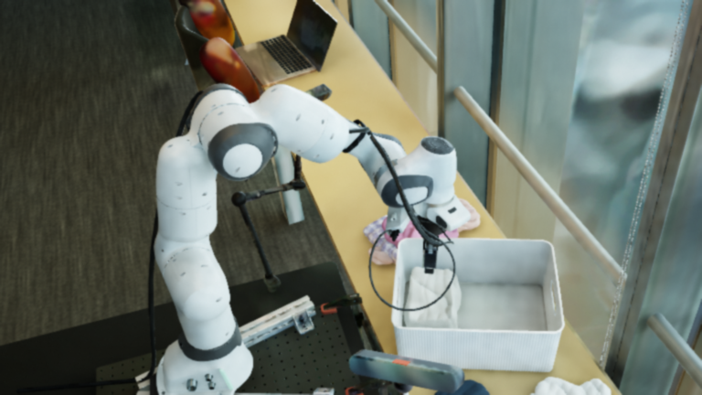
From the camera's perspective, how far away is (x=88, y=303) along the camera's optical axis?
2.982 metres

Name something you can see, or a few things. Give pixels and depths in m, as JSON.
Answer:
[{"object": "laptop", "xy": [314, 29], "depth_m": 2.791}]

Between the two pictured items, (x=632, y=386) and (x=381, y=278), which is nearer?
(x=632, y=386)

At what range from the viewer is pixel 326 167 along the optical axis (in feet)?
7.586

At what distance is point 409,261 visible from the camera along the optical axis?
6.091 ft

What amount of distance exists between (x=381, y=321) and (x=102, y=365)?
709mm

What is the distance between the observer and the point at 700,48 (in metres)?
1.120

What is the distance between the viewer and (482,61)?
2.243 m

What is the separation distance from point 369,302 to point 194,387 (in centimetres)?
51.2

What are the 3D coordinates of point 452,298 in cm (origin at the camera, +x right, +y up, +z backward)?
(25.2, -25.0, -175.8)

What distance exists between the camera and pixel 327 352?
1728 mm

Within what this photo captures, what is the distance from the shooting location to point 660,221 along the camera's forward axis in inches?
53.19

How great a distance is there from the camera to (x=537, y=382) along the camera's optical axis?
1642 mm

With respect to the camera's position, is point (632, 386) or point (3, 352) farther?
point (3, 352)

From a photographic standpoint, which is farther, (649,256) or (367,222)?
(367,222)

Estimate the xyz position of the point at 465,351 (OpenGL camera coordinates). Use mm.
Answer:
(264, -354, -1637)

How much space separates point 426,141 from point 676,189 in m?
0.483

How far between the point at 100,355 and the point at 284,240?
141.1 cm
